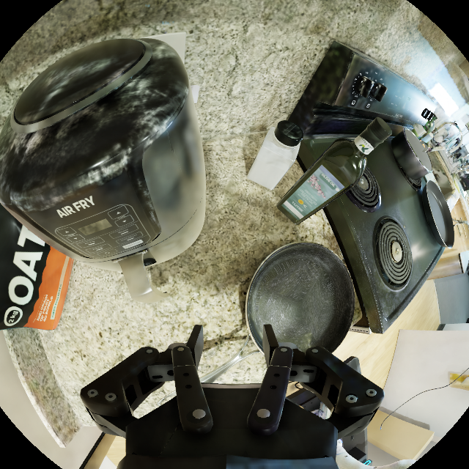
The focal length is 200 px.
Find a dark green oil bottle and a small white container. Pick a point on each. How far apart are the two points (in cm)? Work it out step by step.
Dark green oil bottle: at (308, 193), depth ≈ 35.5 cm
Small white container: at (264, 169), depth ≈ 41.7 cm
Gap across the image ≈ 9.8 cm
Depth gap = 41.7 − 35.5 = 6.2 cm
Straight-line distance = √(gap across the image² + depth gap²) = √(9.8² + 6.2²) = 11.6 cm
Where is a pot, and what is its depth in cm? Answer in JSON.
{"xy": [407, 152], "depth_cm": 52.1}
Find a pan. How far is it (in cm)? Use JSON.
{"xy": [441, 226], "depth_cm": 56.9}
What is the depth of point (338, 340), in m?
0.374
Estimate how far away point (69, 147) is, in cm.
8.7
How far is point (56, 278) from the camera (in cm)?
27.4
